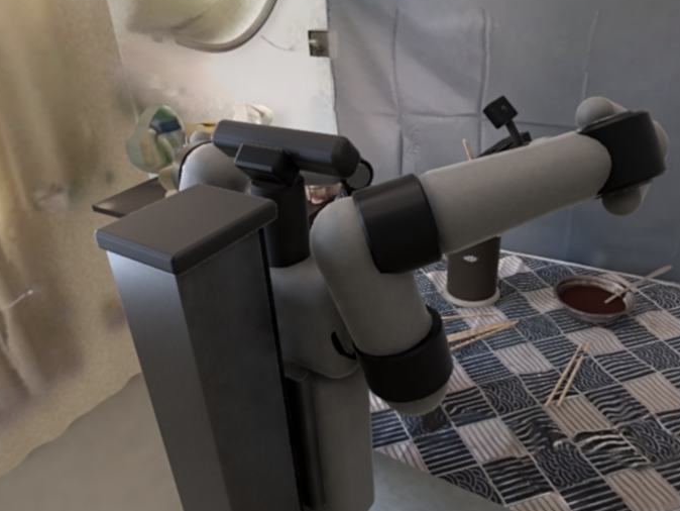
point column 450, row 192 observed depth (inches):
20
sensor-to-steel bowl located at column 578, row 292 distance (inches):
47
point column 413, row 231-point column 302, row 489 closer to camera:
point column 413, row 231
